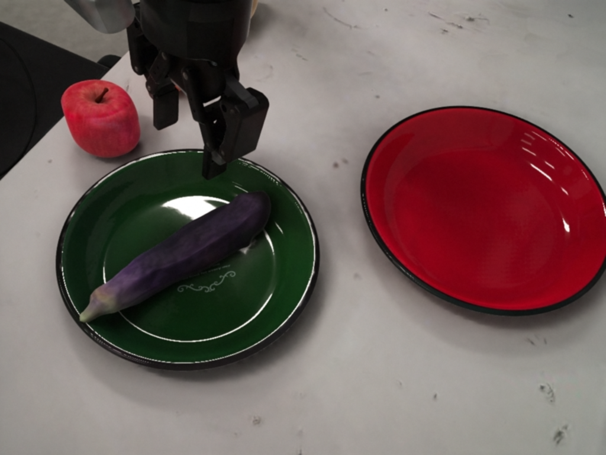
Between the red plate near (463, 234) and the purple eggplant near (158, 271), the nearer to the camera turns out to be the purple eggplant.
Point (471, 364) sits 55.7 cm from the camera.
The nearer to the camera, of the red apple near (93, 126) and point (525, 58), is the red apple near (93, 126).
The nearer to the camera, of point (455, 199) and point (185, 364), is point (185, 364).
